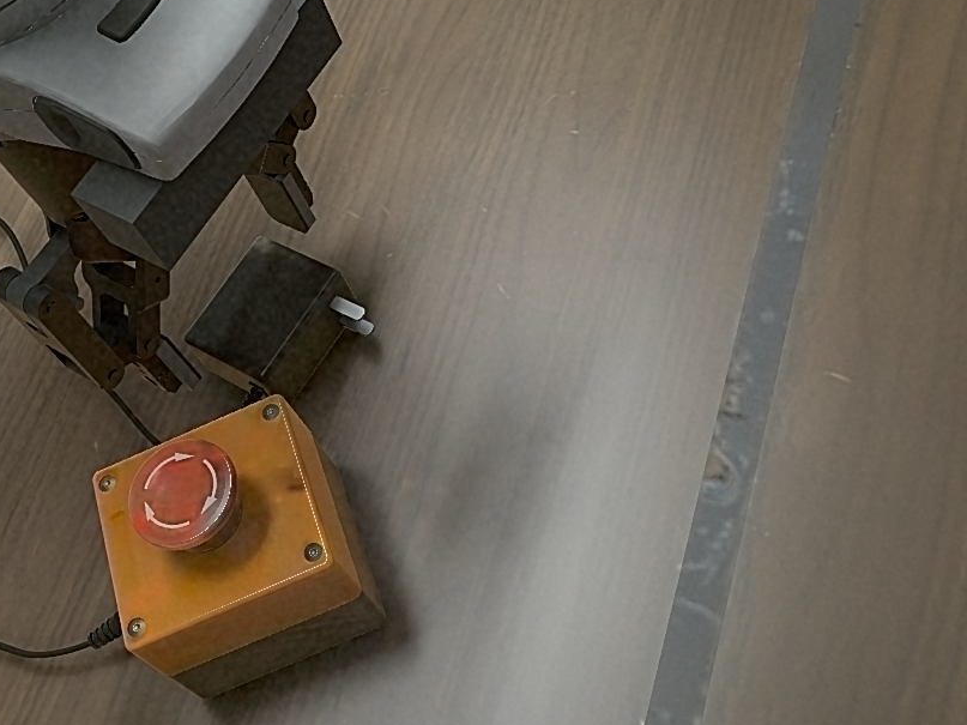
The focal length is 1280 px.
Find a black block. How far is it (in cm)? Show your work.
Pixel: (289, 332)
Edge pixels: (223, 377), (332, 267)
Apparent span = sqrt((332 - 223)^2 + (377 - 267)^2) = 155 px
Physical span ≈ 6.6 cm
Depth = focal length * physical span / apparent span = 1280 * 6.6 / 155 = 54.5 cm
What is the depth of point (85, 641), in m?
0.48
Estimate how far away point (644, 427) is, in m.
0.48
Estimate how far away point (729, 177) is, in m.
0.52
